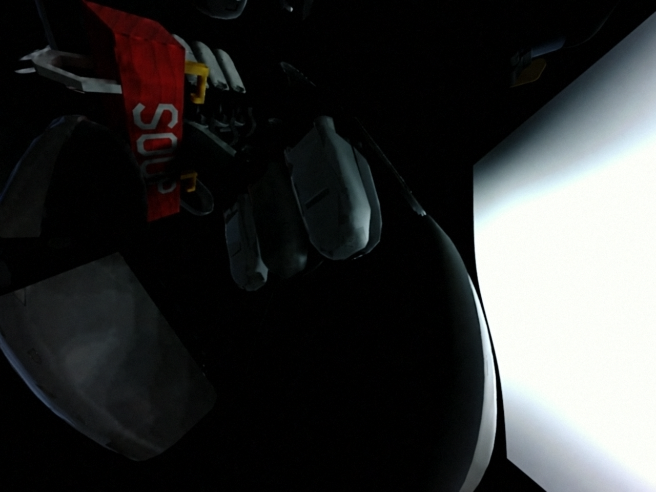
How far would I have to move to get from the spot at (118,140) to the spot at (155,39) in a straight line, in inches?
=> About 1.3 in
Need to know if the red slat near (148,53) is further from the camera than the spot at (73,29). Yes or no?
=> No
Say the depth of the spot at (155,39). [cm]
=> About 6.6 cm
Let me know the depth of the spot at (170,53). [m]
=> About 0.070 m
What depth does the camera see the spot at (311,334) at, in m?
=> About 0.074 m
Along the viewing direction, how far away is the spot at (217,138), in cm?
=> About 10.7 cm
